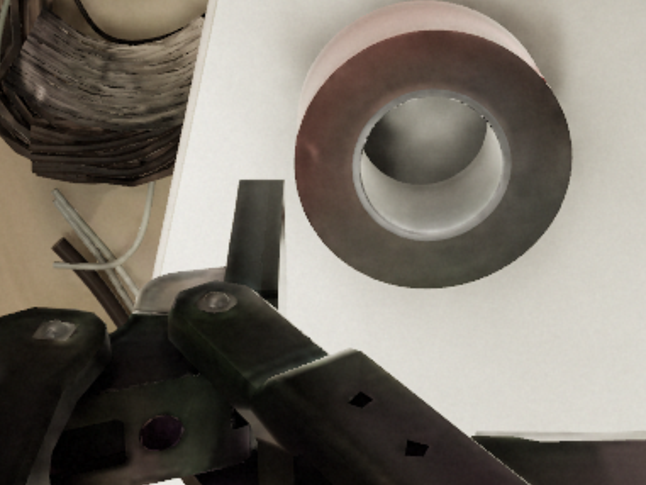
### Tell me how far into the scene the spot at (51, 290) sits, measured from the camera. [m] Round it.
Close to 1.07 m.

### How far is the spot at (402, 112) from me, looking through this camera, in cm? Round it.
The camera is 21 cm from the spot at (402, 112).

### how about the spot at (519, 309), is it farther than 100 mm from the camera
Yes.

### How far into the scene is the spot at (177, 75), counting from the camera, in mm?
The depth is 911 mm.

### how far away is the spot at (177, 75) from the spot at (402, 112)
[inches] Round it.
About 29 in, straight-line.

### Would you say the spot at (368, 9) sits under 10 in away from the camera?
Yes.

